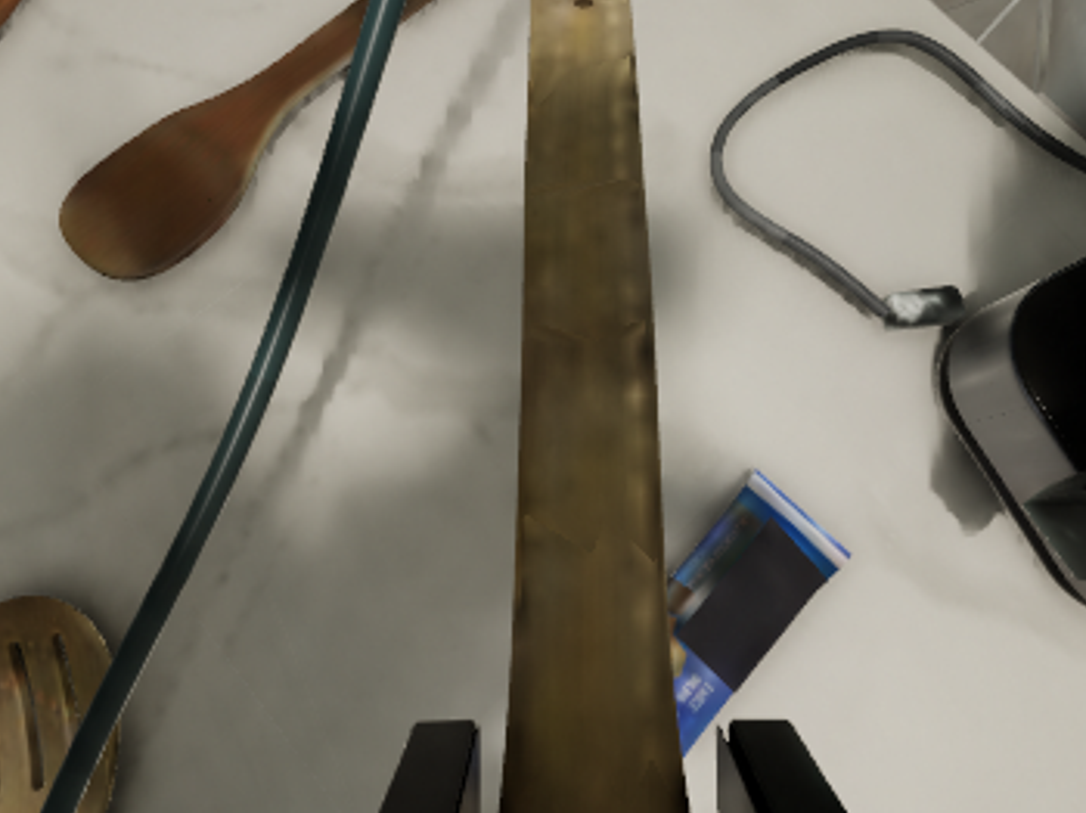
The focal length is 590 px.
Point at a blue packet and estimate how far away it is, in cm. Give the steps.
Position in the image: (736, 631)
Edges: (673, 573), (767, 651)
Apparent size = sqrt((767 - 673)**2 + (651 - 573)**2) = 122 px
Actual size ~ 4.4 cm
Depth = focal length * actual size / apparent size = 590 * 4.4 / 122 = 21.3 cm
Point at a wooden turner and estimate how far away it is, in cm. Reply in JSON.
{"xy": [572, 774], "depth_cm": 6.8}
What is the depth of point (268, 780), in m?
0.21
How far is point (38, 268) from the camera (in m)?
0.25
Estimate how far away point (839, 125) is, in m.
0.29
